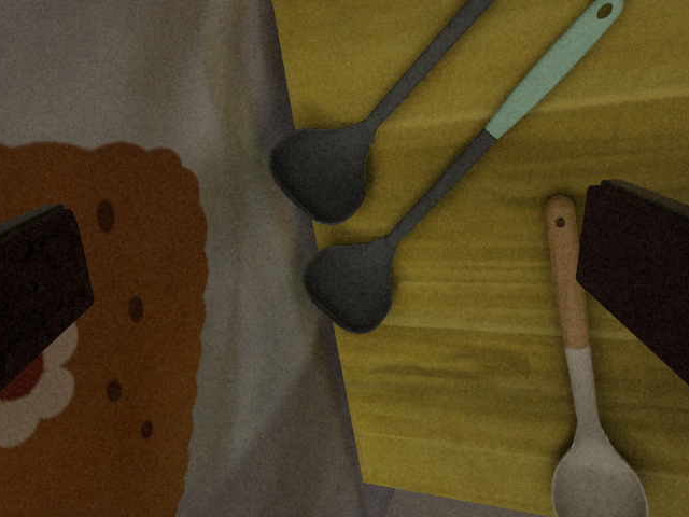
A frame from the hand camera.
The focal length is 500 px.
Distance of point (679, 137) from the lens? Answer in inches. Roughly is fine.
Close to 13 inches.
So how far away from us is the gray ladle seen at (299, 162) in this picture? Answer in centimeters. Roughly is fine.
It's about 42 centimeters away.
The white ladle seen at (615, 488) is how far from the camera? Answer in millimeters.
It's 459 millimeters away.
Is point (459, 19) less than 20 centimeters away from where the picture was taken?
No
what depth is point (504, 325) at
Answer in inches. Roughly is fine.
It's roughly 17 inches from the lens.
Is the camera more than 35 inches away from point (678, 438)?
No
